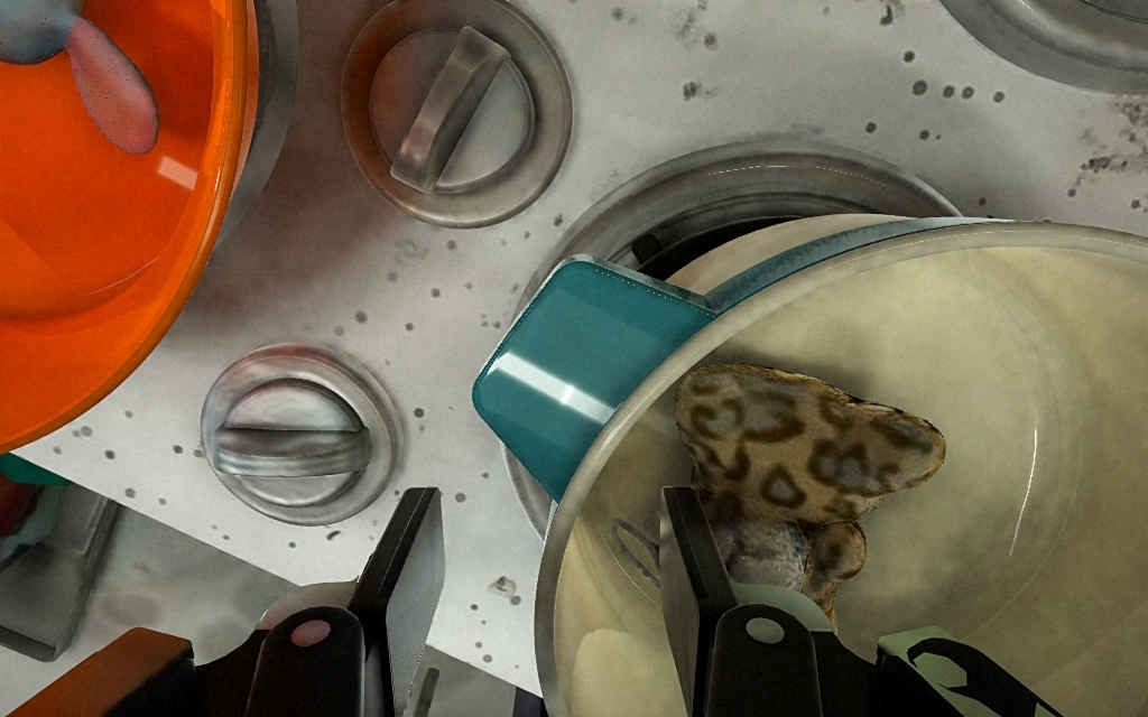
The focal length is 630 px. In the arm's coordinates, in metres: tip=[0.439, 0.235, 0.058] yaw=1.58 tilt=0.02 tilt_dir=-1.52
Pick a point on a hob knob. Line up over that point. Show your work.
Hob knob: at (444, 77)
Spot straight below the gripper: (561, 444)
Offset right in the image ≈ -0.022 m
Offset up in the image ≈ 0.086 m
Image right, in the arm's axes = (cos(yaw), sin(yaw)) = (cos(1.58), sin(1.58)) = (-0.009, 1.000)
Image up, in the arm's axes = (-sin(yaw), cos(yaw)) = (-1.000, -0.009)
Move = offset right × image right + offset up × image up = -0.022 × (-0.009, 1.000) + 0.086 × (-1.000, -0.009) = (-0.086, -0.023) m
Target = tip + move = (0.439, 0.235) + (-0.086, -0.023) = (0.353, 0.212) m
Length of the move = √((-0.086)² + (-0.023)²) = 0.089 m
Lined up before the move (within 0.02 m)? 0.089 ≥ 0.02, so no
